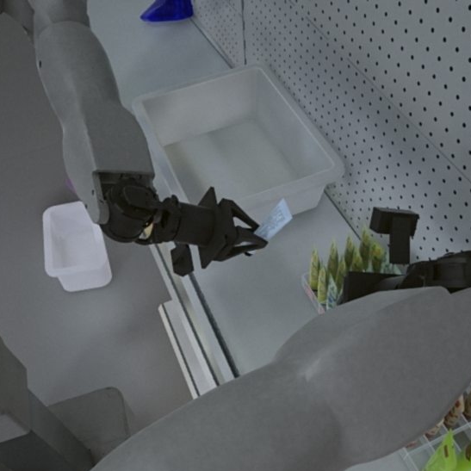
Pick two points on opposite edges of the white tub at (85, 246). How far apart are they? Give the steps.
Actual size ≈ 41.4 cm
Edge pixels: (64, 204), (82, 290)
Size in pixels = √((82 − 64)² + (290 − 204)²) = 88 px
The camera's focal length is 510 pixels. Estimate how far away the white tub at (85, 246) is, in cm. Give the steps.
Depth = focal length × actual size ÷ size in pixels = 510 × 41.4 ÷ 88 = 239.9 cm
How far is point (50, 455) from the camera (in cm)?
124.7
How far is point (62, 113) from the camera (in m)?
0.716
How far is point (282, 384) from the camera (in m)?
0.332
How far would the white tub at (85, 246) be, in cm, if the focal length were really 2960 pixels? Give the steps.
Depth = focal length × actual size ÷ size in pixels = 2960 × 41.4 ÷ 88 = 1392.5 cm
